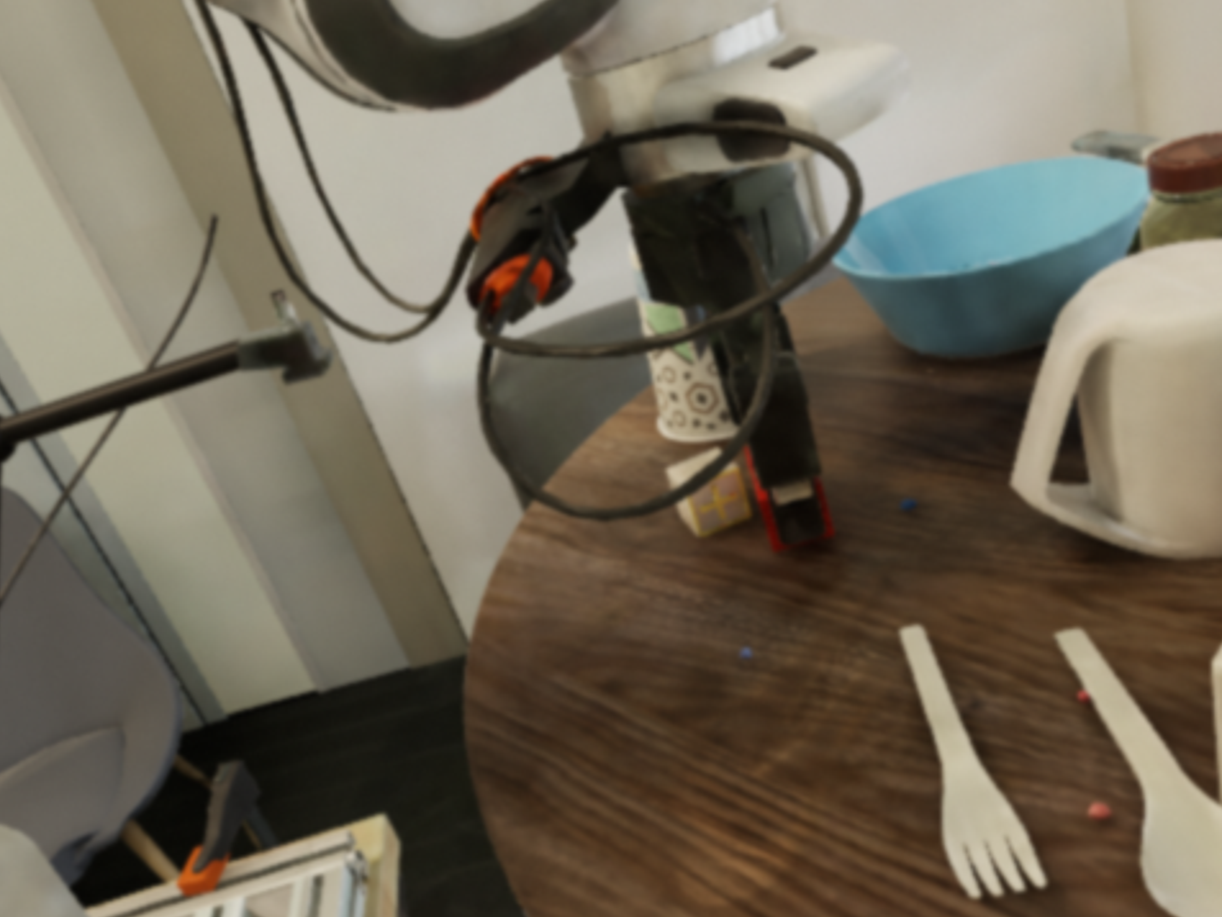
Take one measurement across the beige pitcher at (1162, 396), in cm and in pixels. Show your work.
Real size ≈ 12.1 cm
Opposite edges: (1162, 246), (1162, 557)
Size in the image = 557 - 246 = 311 px
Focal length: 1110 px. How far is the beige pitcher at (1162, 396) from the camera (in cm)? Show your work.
Distance = focal length · real size / size in the image = 1110 · 12.1 / 311 = 43.2 cm
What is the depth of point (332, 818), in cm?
213.9
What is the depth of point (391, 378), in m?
2.186
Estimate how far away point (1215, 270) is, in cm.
40.6
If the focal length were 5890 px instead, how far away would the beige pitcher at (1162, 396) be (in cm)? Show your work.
Distance = focal length · real size / size in the image = 5890 · 12.1 / 311 = 229.2 cm
